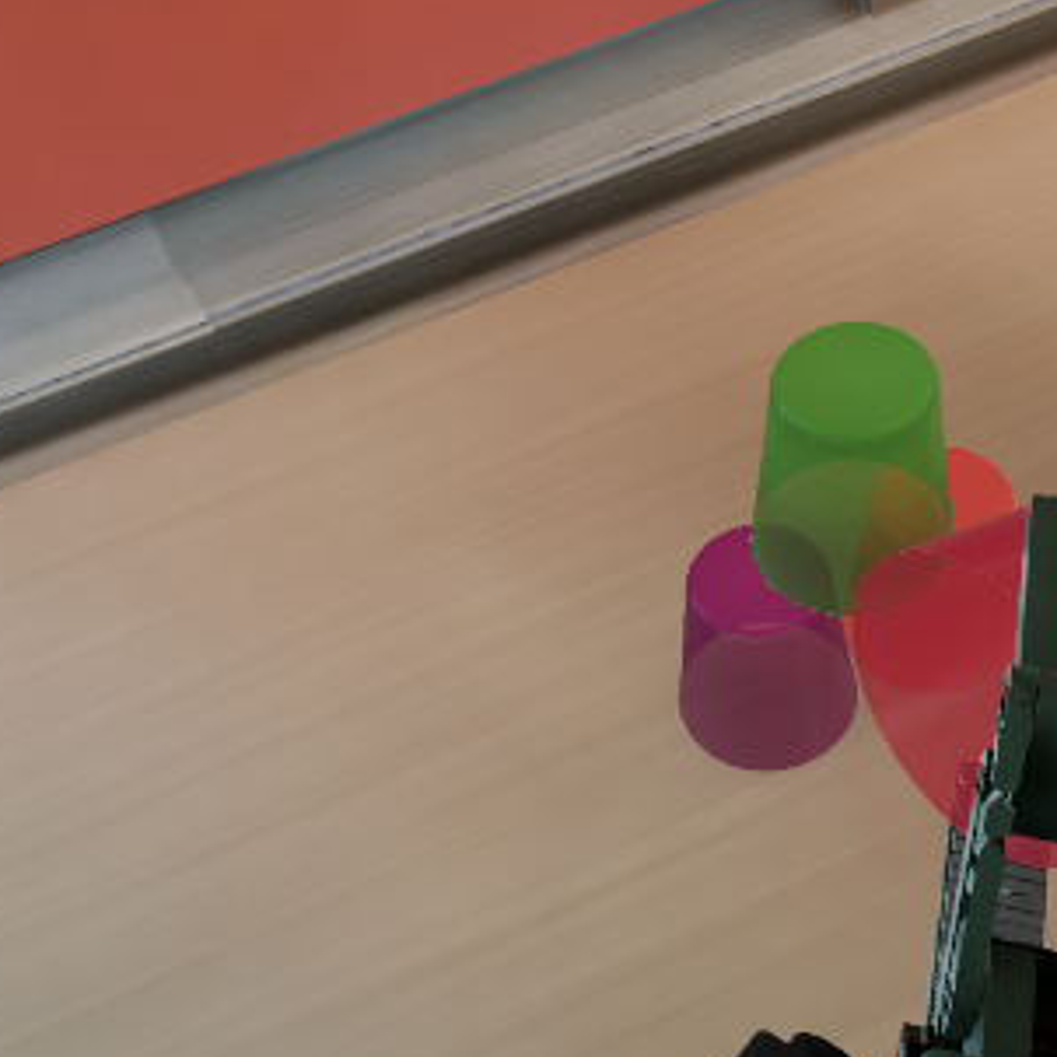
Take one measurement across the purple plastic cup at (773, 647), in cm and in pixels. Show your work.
Actual span ~ 6.5 cm
Edges: (682, 647), (847, 647)
Span in the image = 847 - 682 = 165 px
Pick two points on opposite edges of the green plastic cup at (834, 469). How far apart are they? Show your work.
Actual span ~ 6.5 cm
Edges: (759, 469), (947, 469)
Span in the image = 947 - 759 = 188 px
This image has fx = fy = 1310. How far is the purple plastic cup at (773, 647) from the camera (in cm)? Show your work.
Distance from the camera = focal length * actual span / span in the image = 1310 * 6.5 / 165 = 51.6 cm
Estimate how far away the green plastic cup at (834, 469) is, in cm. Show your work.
Distance from the camera = focal length * actual span / span in the image = 1310 * 6.5 / 188 = 45.3 cm
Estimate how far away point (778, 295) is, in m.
0.700
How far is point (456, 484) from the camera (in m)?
0.652
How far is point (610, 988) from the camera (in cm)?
50.3
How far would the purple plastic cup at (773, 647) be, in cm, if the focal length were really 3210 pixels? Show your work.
Distance from the camera = focal length * actual span / span in the image = 3210 * 6.5 / 165 = 126.5 cm
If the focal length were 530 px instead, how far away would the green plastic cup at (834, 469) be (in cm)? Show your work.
Distance from the camera = focal length * actual span / span in the image = 530 * 6.5 / 188 = 18.3 cm
